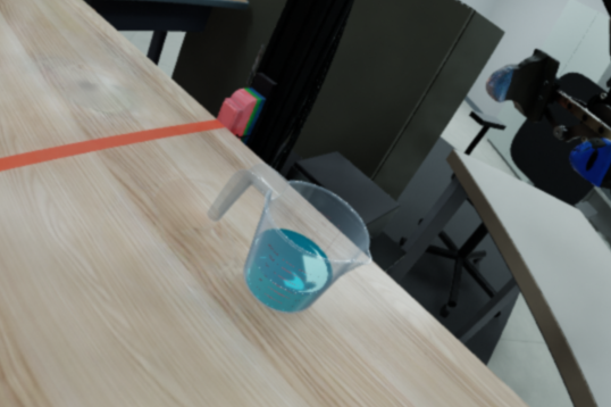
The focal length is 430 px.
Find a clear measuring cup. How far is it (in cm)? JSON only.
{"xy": [301, 224], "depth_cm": 40.0}
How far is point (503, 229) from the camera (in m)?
0.771
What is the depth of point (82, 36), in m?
0.629
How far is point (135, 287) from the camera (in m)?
0.325
